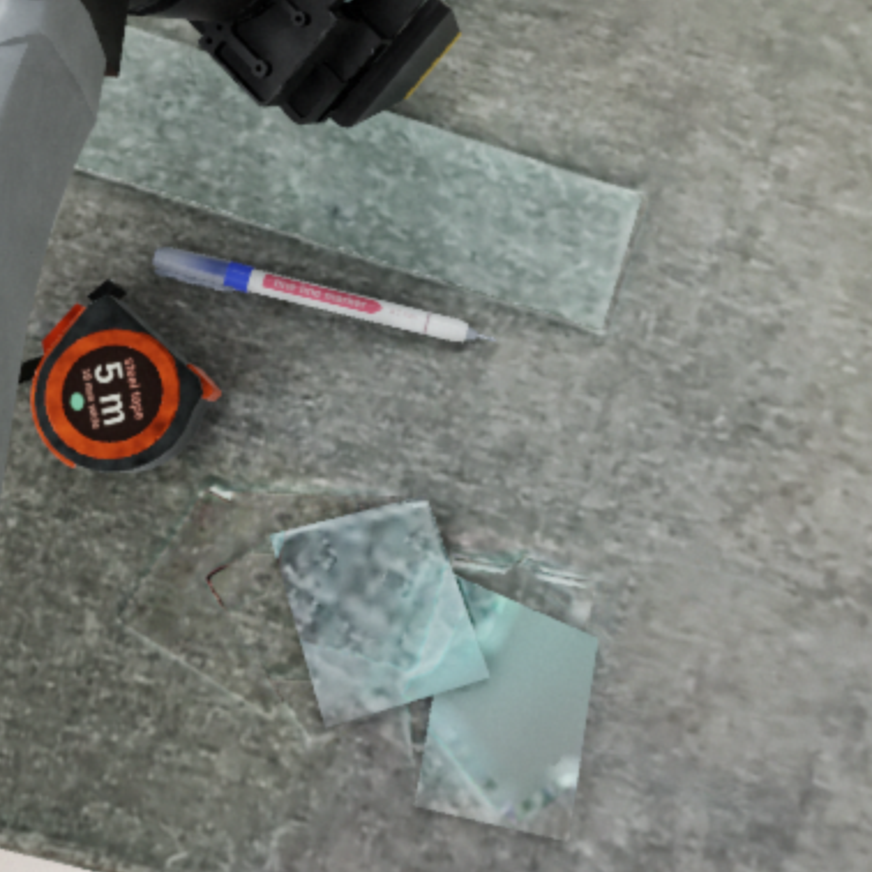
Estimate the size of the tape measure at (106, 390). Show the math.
Actual span ~ 7.1 cm
Opposite edges: (50, 332), (172, 458)
Apparent span = sqrt((172 - 50)**2 + (458 - 332)**2) = 175 px
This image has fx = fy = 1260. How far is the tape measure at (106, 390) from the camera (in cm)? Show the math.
Depth = focal length * actual span / apparent span = 1260 * 7.1 / 175 = 51.1 cm
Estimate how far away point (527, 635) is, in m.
0.533
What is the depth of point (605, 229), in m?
0.566
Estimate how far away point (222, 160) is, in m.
0.551
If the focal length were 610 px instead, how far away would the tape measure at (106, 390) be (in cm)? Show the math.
Depth = focal length * actual span / apparent span = 610 * 7.1 / 175 = 24.7 cm
